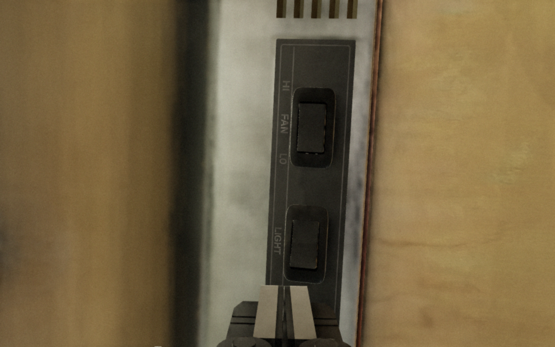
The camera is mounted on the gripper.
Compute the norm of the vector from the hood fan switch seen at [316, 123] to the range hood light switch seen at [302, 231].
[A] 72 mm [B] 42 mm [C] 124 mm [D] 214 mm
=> [B] 42 mm
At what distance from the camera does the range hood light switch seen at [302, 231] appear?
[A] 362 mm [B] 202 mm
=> [B] 202 mm
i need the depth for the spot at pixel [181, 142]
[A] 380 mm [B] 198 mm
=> [B] 198 mm
